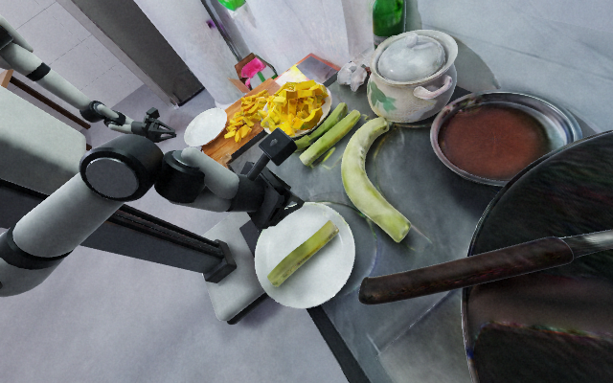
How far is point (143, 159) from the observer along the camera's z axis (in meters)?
0.249

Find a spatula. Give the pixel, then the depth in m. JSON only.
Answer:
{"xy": [503, 259], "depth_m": 0.181}

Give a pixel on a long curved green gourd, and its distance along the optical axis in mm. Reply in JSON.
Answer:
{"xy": [391, 216], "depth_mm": 408}

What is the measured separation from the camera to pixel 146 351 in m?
1.267

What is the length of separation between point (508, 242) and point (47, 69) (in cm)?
115.3

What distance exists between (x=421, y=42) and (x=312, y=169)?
0.332 meters

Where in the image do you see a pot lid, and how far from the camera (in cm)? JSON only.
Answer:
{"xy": [394, 62], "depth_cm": 45.4}

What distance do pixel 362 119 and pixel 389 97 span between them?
4.36 inches

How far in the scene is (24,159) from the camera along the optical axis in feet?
1.382

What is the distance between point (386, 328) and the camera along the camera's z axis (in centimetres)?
36.9

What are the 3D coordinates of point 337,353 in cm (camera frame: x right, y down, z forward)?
(5.0, 26.2, 37.4)

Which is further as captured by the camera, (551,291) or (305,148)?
(305,148)

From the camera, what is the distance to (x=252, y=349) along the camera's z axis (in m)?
1.104

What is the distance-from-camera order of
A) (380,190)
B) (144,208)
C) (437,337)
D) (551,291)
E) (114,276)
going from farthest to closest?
(144,208), (114,276), (380,190), (437,337), (551,291)

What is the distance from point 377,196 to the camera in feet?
1.419

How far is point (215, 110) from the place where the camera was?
97.8 cm

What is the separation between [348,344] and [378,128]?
41.8cm

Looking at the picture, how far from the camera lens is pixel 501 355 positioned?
174mm

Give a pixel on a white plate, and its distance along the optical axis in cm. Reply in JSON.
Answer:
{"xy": [327, 105], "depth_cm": 61.1}

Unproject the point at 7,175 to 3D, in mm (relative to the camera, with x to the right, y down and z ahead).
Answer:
(-546, -29, 423)

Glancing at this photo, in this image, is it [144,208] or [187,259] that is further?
[144,208]
